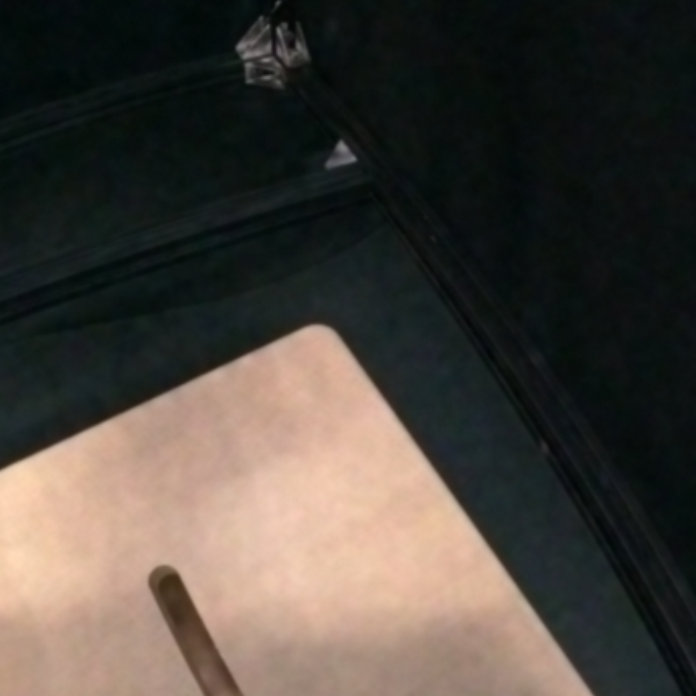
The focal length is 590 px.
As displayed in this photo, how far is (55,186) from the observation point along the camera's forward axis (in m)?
0.355

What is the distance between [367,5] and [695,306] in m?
0.251

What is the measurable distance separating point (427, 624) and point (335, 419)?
0.191 ft

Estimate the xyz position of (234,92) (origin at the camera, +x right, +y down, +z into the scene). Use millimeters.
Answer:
(-85, -195, 418)

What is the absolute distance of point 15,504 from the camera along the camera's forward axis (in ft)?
0.443

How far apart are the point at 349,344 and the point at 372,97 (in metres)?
0.169

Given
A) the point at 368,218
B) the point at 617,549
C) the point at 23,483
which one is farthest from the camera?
the point at 368,218

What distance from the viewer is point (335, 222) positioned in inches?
13.62

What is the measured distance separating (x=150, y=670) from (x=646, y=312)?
0.206 metres

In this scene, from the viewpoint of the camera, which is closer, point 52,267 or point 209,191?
point 52,267

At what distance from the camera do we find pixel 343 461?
150 millimetres

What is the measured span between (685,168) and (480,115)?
0.118 meters

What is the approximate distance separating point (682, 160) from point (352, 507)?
15.1cm

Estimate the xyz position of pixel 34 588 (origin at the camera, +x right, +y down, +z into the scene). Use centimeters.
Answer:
(-7.6, 6.1, 12.4)

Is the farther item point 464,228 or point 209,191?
point 209,191

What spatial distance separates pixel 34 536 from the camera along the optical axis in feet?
0.430

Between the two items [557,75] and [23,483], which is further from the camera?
[557,75]

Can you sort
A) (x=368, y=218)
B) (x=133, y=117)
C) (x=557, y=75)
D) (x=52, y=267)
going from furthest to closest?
1. (x=133, y=117)
2. (x=368, y=218)
3. (x=52, y=267)
4. (x=557, y=75)

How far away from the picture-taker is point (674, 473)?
222 millimetres

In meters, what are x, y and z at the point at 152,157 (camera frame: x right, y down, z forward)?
(-0.132, -0.130, 0.373)

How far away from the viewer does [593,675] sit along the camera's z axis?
0.705ft

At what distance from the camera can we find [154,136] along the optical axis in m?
0.386

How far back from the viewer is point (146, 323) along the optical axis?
29.7cm
